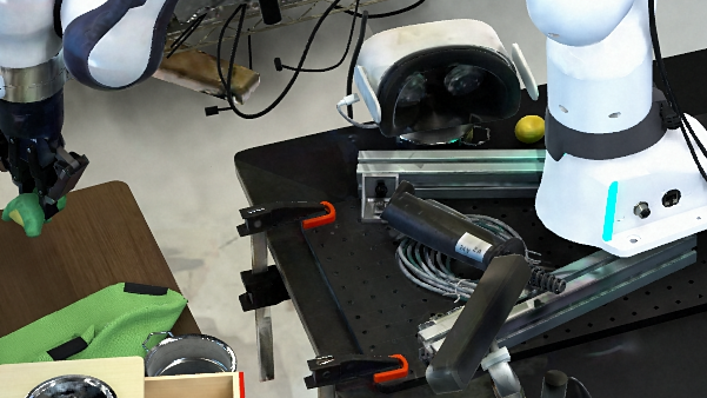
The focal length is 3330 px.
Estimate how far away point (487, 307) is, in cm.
311.6
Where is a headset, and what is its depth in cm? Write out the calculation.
Pixel: (467, 55)
Edges: (357, 87), (525, 61)
Apparent span = √((525 - 357)² + (87 - 61)²) = 170 px
True span ≈ 19.2 cm
Distance = focal length × true span / apparent span = 3330 × 19.2 / 170 = 376.1 cm
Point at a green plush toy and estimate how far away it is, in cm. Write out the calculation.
Pixel: (28, 203)
Edges: (16, 197), (36, 237)
Apparent span = √((36 - 16)² + (237 - 197)²) = 45 px
True span ≈ 4.8 cm
Distance = focal length × true span / apparent span = 3330 × 4.8 / 45 = 355.2 cm
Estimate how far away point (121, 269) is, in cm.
364.6
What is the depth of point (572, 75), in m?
3.433
